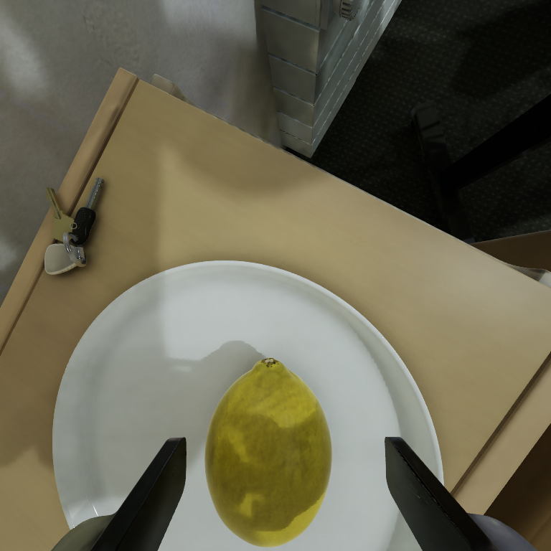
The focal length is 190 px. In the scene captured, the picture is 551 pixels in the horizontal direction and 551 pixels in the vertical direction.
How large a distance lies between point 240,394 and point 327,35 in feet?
1.927

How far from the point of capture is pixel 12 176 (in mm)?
200

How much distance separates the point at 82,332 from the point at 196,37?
42.0cm

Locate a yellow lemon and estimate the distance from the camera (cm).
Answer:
(260, 479), 7.2 cm

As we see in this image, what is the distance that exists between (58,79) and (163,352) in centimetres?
29.5

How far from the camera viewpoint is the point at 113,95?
0.515 ft

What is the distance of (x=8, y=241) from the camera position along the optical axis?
22.2 cm

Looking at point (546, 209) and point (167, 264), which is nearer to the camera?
point (167, 264)

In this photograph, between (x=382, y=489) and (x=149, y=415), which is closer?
(x=382, y=489)

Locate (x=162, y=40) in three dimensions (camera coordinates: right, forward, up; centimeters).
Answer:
(-14.8, 24.8, 30.7)

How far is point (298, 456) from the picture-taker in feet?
0.251

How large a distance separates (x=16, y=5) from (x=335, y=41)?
49.5cm

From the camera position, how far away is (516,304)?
0.397ft

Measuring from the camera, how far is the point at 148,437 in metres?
0.147

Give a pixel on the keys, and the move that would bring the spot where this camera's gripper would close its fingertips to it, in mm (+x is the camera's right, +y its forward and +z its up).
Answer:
(66, 255), offset (-177, 62, 96)

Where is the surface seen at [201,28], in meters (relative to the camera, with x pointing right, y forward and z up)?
(-0.108, 0.280, 0.364)

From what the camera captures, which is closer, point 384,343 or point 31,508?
point 384,343

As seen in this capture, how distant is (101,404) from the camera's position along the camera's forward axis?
0.499 feet

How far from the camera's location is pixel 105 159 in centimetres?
16.1
